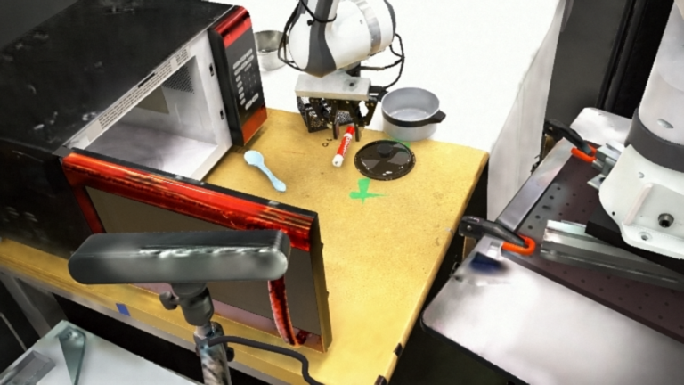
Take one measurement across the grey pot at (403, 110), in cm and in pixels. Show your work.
Real size ≈ 12.0 cm
Edges: (382, 118), (439, 109)
Size in pixels = sqrt((439 - 382)^2 + (118 - 109)^2) = 58 px
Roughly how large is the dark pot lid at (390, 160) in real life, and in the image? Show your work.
Real size ≈ 12.3 cm
Edges: (354, 160), (415, 160)
Size in pixels = 415 - 354 = 61 px
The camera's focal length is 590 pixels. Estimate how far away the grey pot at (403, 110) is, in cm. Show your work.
Depth = focal length * real size / size in pixels = 590 * 12.0 / 58 = 122.1 cm
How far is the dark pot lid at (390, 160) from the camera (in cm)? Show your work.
Depth = focal length * real size / size in pixels = 590 * 12.3 / 61 = 119.0 cm
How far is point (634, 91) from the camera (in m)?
1.979
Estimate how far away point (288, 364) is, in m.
0.873
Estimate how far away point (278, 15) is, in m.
1.717
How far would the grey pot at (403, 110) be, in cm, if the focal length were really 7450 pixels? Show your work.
Depth = focal length * real size / size in pixels = 7450 * 12.0 / 58 = 1541.4 cm
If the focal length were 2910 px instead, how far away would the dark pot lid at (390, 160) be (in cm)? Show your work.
Depth = focal length * real size / size in pixels = 2910 * 12.3 / 61 = 586.8 cm
